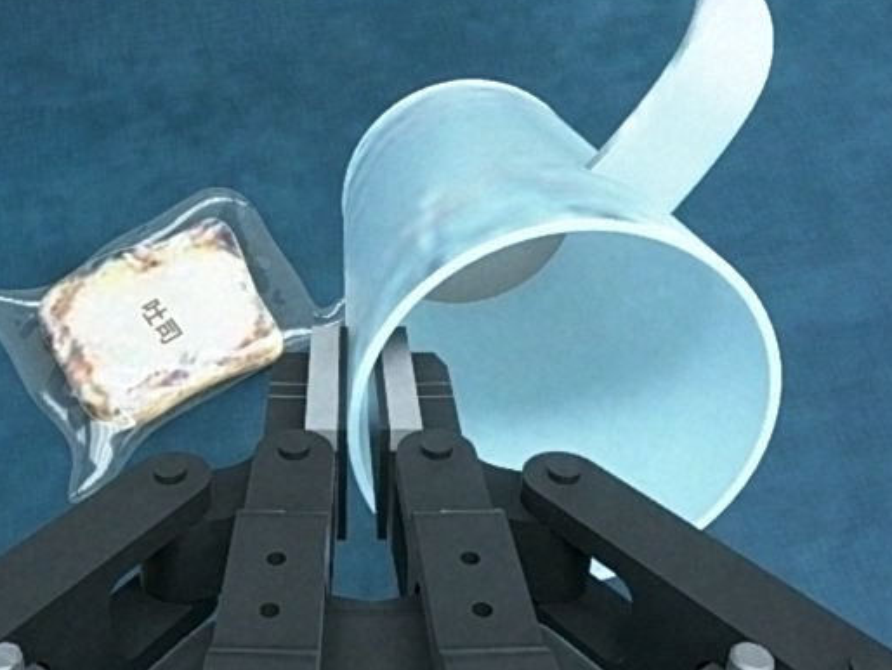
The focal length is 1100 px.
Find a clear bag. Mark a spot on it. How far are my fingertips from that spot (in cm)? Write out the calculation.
Where the fingertips would meet: pixel (358, 388), depth ≈ 20.3 cm
Clear bag: pixel (219, 294), depth ≈ 47.7 cm
Ahead = object depth - fingertip depth = 47.7 - 20.3 = 27.4 cm
Right of the fingertips ≈ -5.3 cm
Down from the fingertips ≈ -1.8 cm
Total distance = sqrt(ahead^2 + right^2 + down^2) = sqrt(27.4^2 + (-5.3)^2 + (-1.8)^2) = 28.0 cm
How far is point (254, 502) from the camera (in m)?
0.154
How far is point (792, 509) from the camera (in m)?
0.450
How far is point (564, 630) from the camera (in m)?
0.159
